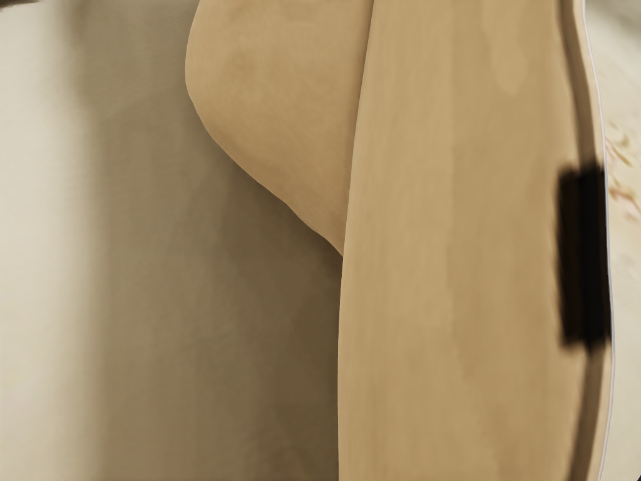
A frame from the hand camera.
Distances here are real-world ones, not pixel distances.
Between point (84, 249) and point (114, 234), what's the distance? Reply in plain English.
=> Close to 0.9 centimetres.
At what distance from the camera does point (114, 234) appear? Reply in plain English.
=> I'd estimate 16.3 centimetres.
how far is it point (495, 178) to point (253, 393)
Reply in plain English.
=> It comes to 11.1 centimetres.
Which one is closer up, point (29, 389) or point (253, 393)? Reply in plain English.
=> Point (29, 389) is closer.
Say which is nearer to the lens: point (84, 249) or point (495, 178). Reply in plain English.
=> Should be point (495, 178).
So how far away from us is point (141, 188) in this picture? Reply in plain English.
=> Around 17.5 centimetres.
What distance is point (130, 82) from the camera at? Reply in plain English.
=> 19.5 centimetres or so.
